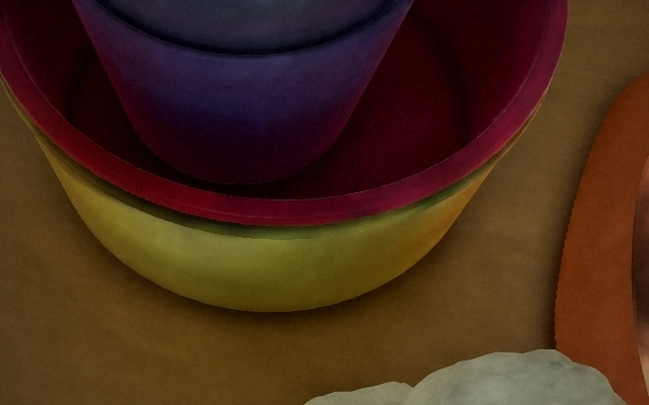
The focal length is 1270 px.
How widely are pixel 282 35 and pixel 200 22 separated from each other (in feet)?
0.049

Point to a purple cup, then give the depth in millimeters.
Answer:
(296,106), 245 millimeters

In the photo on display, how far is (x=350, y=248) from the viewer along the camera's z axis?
241mm

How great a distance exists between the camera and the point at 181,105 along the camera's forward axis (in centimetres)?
24.4

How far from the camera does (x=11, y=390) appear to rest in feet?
0.861

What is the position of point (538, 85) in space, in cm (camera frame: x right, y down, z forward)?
(4.1, -2.2, 24.1)

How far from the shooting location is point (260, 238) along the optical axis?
22.8 cm

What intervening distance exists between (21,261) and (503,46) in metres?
0.115

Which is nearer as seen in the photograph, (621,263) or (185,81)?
(185,81)

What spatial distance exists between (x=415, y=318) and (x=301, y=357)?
0.027m

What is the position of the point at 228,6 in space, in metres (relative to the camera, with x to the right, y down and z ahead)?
(-0.016, -0.033, 0.212)

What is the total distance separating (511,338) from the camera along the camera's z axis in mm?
277

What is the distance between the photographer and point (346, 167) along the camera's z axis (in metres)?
0.287

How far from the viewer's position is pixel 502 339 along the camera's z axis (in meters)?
0.277

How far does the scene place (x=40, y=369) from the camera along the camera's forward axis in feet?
0.871

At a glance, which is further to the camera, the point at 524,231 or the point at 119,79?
the point at 524,231

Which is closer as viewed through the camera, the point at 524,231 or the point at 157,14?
the point at 157,14

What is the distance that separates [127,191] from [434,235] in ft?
0.231
